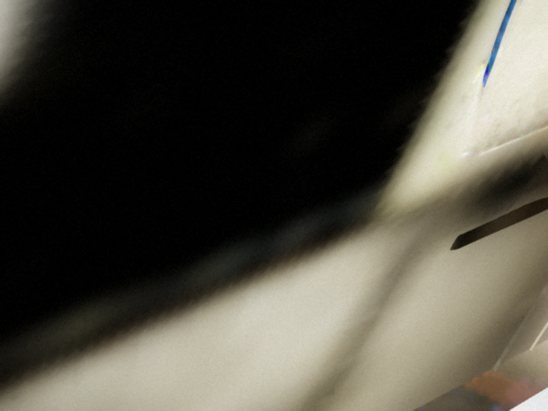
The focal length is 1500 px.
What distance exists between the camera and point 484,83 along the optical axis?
7.327 feet

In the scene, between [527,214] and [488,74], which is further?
[527,214]

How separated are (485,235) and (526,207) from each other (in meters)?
0.10

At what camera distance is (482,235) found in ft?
8.85

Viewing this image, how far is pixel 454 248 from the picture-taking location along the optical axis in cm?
266.0

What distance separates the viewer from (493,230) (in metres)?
2.71

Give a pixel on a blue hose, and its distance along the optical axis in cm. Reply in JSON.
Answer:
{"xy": [501, 31], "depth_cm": 213.2}

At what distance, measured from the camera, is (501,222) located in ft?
8.91

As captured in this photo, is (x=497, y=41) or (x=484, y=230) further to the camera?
(x=484, y=230)

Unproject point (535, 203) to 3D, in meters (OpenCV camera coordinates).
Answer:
(0.482, -0.003, 2.761)

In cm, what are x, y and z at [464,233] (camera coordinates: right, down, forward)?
(33.7, 5.0, 264.6)

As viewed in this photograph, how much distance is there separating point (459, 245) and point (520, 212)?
0.514ft

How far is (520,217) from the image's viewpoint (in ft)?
9.04

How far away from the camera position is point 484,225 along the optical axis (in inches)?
105.42

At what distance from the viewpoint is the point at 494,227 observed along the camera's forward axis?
8.891 ft

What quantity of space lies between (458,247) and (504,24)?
63.5 cm

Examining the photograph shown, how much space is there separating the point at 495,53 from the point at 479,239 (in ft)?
1.98
